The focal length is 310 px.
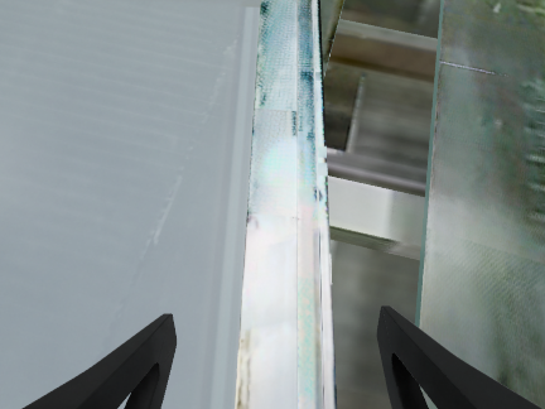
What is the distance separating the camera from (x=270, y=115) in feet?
0.533

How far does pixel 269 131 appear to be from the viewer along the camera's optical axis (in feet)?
0.521

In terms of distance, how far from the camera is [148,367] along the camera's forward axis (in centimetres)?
9.1

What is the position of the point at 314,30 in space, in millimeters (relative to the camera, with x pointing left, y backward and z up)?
(-27, -187, 107)

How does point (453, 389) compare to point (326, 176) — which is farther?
point (326, 176)

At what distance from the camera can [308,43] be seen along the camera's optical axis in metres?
0.195

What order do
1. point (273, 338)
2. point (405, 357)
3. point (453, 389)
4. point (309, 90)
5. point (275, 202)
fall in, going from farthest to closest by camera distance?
point (309, 90) > point (275, 202) > point (273, 338) > point (405, 357) > point (453, 389)

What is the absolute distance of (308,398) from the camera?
0.127 m

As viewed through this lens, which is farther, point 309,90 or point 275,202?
point 309,90

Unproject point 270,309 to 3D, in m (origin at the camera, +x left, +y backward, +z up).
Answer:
(0.000, -0.129, -0.043)

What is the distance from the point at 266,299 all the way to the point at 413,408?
2.49 inches

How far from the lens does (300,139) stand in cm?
17.0

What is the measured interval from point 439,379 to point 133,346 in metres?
0.076

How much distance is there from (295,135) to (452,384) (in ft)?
0.402

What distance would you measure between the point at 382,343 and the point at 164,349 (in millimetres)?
71

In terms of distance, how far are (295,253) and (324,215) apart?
23mm

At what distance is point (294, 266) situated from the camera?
0.441ft

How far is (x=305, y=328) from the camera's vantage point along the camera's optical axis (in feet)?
0.446

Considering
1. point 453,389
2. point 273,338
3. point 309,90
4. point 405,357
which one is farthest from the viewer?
point 309,90

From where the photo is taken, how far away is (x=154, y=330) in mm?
95

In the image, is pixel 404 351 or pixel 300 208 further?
pixel 300 208

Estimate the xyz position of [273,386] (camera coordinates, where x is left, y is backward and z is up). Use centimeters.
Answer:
(-0.1, -11.9, -6.9)

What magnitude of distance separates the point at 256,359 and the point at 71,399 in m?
0.070
